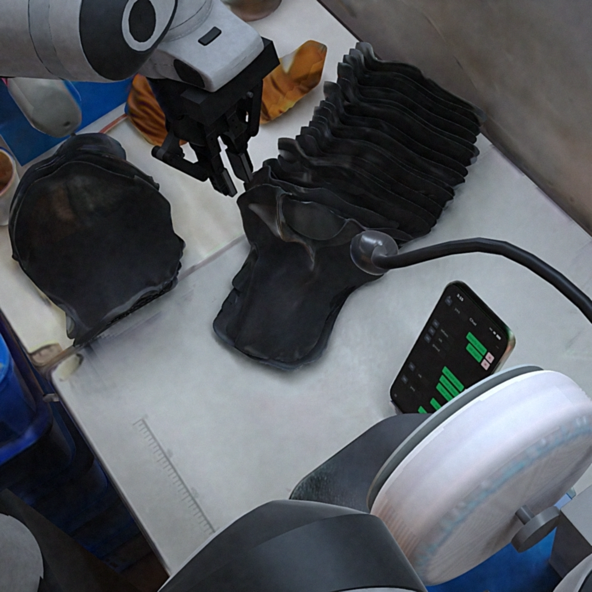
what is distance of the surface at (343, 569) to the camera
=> Around 327 mm.
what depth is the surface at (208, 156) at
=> The surface at (208, 156) sits about 979 mm away.
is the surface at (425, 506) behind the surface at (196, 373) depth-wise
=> no
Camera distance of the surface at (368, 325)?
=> Its depth is about 1066 mm.
